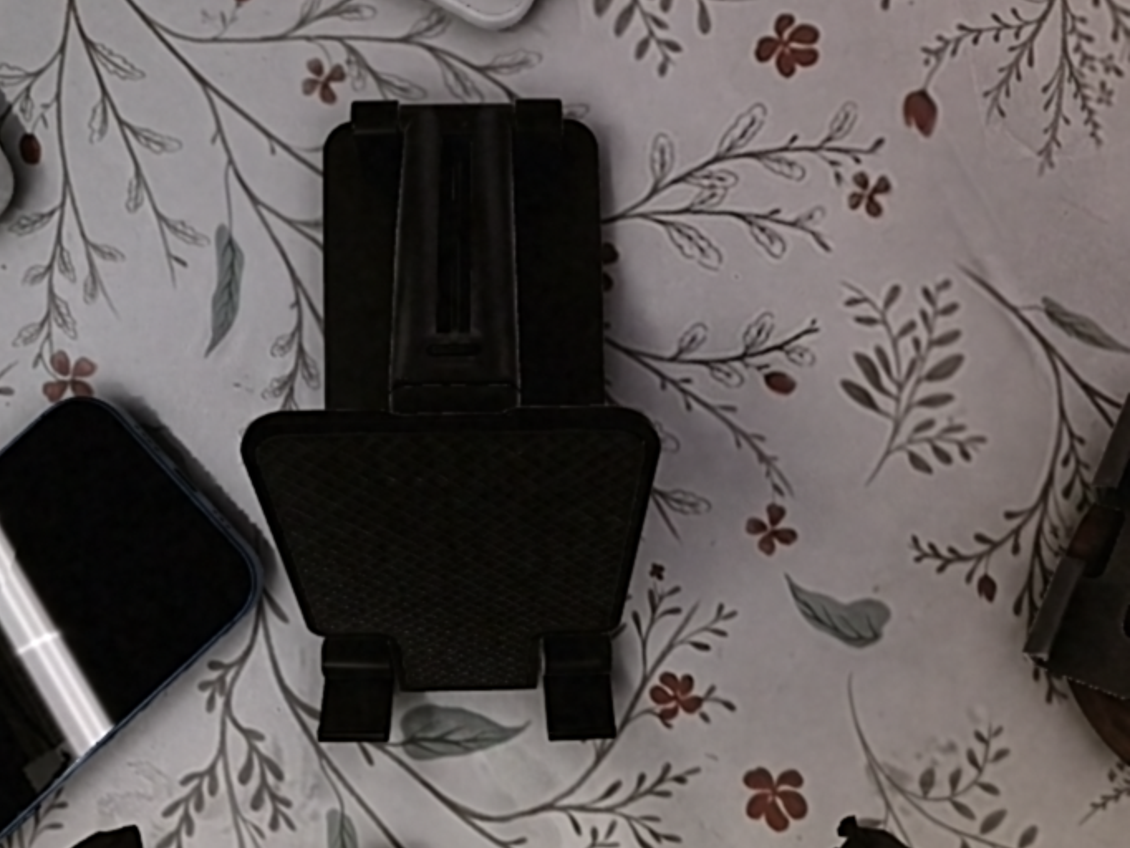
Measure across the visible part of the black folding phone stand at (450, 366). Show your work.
Actual size ~ 13.7 cm
Edge pixels: (450, 102), (450, 690)
Size in pixels = 690 - 102 = 588 px
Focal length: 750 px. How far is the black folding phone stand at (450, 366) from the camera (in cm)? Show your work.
Distance = focal length * actual size / size in pixels = 750 * 13.7 / 588 = 17.5 cm
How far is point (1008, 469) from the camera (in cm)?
19.8
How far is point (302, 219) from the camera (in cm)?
20.0
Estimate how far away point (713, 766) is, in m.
0.195
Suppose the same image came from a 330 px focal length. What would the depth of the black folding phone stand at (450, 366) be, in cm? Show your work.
Distance = focal length * actual size / size in pixels = 330 * 13.7 / 588 = 7.7 cm
